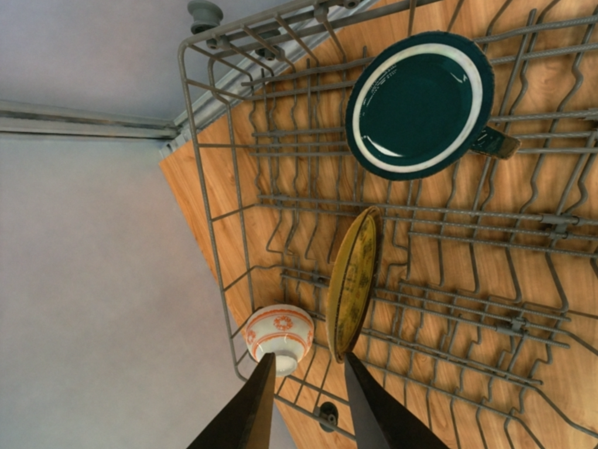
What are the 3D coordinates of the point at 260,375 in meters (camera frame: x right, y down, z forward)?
(-0.019, 0.073, 0.098)

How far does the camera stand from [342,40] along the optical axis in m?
0.212

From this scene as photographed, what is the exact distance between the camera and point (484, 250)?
0.220m

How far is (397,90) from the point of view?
12.8 cm

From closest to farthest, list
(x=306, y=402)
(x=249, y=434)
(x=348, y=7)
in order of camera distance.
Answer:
(x=249, y=434), (x=348, y=7), (x=306, y=402)

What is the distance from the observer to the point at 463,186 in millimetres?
210

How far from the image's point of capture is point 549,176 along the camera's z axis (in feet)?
0.600

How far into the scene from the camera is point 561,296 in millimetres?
172

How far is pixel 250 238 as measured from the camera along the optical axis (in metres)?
0.351

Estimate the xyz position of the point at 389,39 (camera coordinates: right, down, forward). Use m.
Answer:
(0.086, -0.178, 0.197)

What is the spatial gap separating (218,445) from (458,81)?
19.5 cm

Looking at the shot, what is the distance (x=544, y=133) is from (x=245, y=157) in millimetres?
313

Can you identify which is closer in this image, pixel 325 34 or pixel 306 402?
pixel 325 34

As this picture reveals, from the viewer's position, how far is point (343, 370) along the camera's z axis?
1.188 feet

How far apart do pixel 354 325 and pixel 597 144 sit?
25.7cm

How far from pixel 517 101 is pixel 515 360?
0.271m

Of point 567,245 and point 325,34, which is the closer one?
point 567,245
